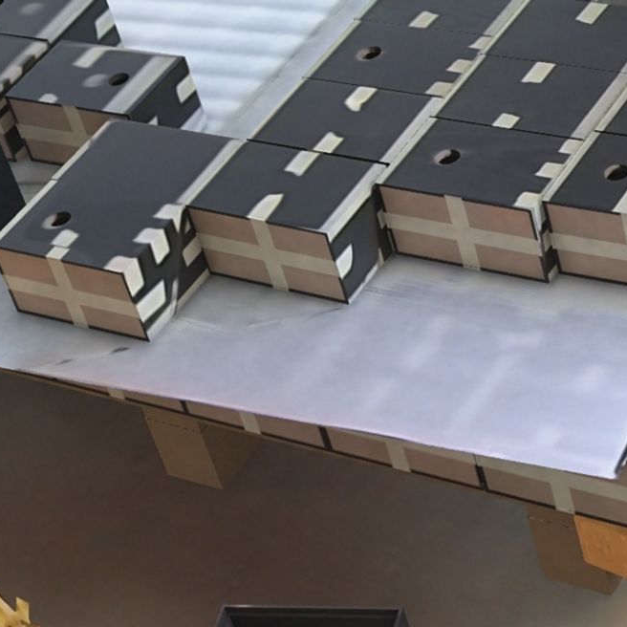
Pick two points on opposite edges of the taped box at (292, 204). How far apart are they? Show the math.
True span ≈ 17.3 cm
Edge pixels: (277, 289), (302, 150)
Span in pixels = √((302 − 277)² + (289 − 150)²) = 141 px
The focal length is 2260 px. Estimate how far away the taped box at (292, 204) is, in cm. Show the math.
Distance from the camera = focal length × true span / span in pixels = 2260 × 17.3 / 141 = 277.3 cm
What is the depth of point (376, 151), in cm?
272.9
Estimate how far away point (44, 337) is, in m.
2.787
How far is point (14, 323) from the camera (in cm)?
282.4
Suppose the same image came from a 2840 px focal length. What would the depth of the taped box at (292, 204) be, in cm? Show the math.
Distance from the camera = focal length × true span / span in pixels = 2840 × 17.3 / 141 = 348.5 cm
